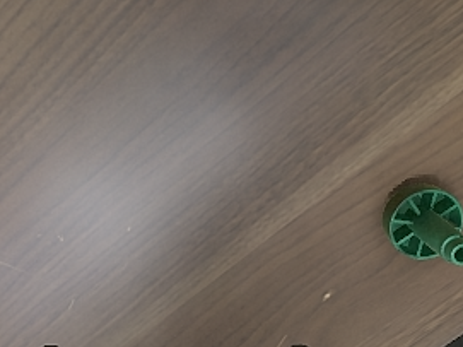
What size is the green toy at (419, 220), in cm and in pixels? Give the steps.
Real size ~ 3.6 cm
Endpoints: (383, 216), (462, 226)
Apparent size = sqrt((462 - 383)**2 + (226 - 216)**2) = 80 px
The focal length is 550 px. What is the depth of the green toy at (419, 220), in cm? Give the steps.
Distance = focal length * real size / apparent size = 550 * 3.6 / 80 = 24.8 cm
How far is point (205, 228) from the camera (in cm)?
26.9
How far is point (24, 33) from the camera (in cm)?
24.0
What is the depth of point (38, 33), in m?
0.240
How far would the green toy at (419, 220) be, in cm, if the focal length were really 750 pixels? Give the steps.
Distance = focal length * real size / apparent size = 750 * 3.6 / 80 = 33.8 cm
